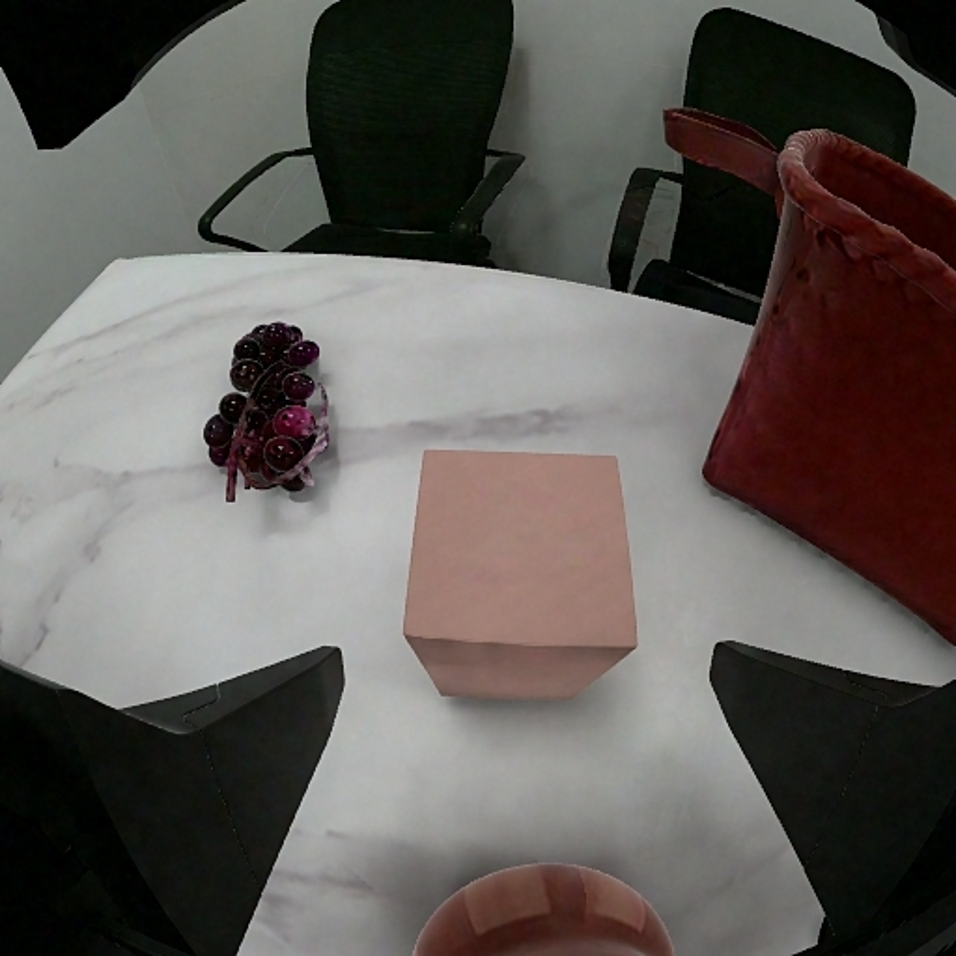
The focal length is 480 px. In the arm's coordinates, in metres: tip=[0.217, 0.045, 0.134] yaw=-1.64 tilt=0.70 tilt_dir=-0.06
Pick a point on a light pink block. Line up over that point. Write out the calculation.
Light pink block: pixel (492, 549)
Spot straight below the gripper: (511, 719)
Gap right in the image ~ -0.010 m
Gap up in the image ~ 0.034 m
Image right, in the arm's axes = (cos(yaw), sin(yaw)) = (cos(-1.64), sin(-1.64)) = (-0.069, -0.998)
Image up, in the arm's axes = (-sin(yaw), cos(yaw)) = (0.998, -0.069)
Move = gap right * image right + gap up * image up = -0.010 * (-0.069, -0.998) + 0.034 * (0.998, -0.069) = (0.035, 0.008) m
New position = tip + move = (0.217, 0.045) + (0.035, 0.008) = (0.252, 0.053) m
Length of the move = sqrt(0.035**2 + 0.008**2) = 0.036 m
Lined up to begin with (within 0.02 m)? 0.036 >= 0.02, so no
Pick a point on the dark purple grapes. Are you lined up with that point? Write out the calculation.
Dark purple grapes: pixel (279, 391)
Spot straight below the gripper: (511, 719)
Gap right in the image ~ -0.145 m
Gap up in the image ~ 0.182 m
Image right, in the arm's axes = (cos(yaw), sin(yaw)) = (cos(-1.64), sin(-1.64)) = (-0.069, -0.998)
Image up, in the arm's axes = (-sin(yaw), cos(yaw)) = (0.998, -0.069)
Move = gap right * image right + gap up * image up = -0.145 * (-0.069, -0.998) + 0.182 * (0.998, -0.069) = (0.192, 0.132) m
New position = tip + move = (0.217, 0.045) + (0.192, 0.132) = (0.409, 0.177) m
Length of the move = sqrt(0.192**2 + 0.132**2) = 0.233 m
Lined up (within 0.02 m)? 0.233 >= 0.02, so no
